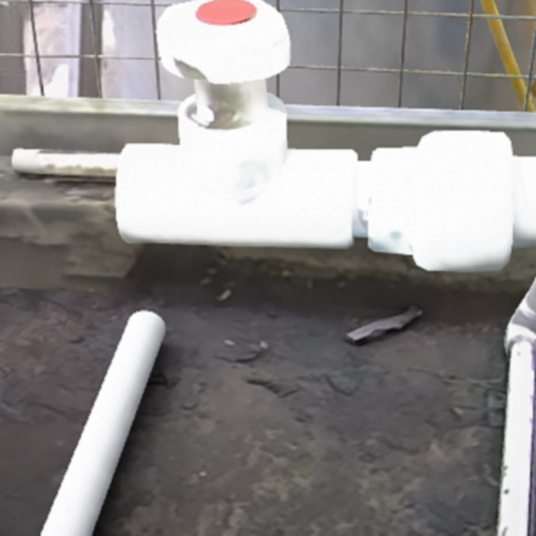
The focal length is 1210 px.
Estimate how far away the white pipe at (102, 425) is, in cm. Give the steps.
Actual size ≈ 3.1 cm
Edge pixels: (88, 420), (127, 436)
Size in pixels = √((127 − 88)² + (436 − 420)²) = 42 px
Depth = focal length × actual size ÷ size in pixels = 1210 × 3.1 ÷ 42 = 89.3 cm
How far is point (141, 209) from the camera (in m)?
0.470
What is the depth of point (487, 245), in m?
0.453
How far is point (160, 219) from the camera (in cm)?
47.1
